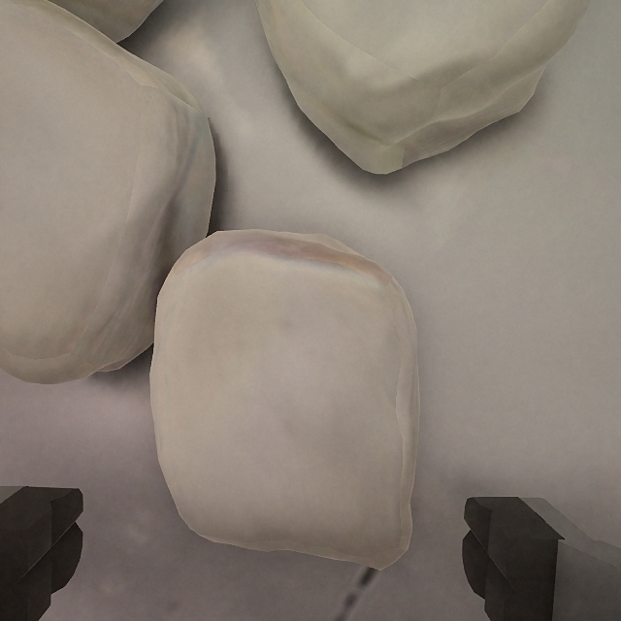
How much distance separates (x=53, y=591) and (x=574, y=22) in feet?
0.53

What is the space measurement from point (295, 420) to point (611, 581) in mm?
65

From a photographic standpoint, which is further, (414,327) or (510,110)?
(510,110)

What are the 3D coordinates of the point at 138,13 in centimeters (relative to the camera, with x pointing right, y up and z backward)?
(-5.1, 8.8, -12.4)

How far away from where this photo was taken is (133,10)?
0.400 ft

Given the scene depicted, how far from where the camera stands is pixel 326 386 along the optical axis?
0.10 m

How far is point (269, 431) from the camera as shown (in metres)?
0.10

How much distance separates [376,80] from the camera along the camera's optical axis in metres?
0.09

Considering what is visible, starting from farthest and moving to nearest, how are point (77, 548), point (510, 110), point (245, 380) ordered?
point (510, 110) > point (245, 380) > point (77, 548)

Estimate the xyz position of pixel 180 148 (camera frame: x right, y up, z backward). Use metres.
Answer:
(-0.031, 0.038, -0.099)

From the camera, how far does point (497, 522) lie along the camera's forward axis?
0.07 metres

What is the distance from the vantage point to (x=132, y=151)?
0.09m

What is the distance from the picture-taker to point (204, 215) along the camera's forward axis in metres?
0.12

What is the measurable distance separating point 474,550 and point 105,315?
94mm

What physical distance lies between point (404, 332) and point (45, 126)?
0.10 meters

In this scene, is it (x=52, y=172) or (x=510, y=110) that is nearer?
(x=52, y=172)

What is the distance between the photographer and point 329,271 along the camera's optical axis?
9.5 cm
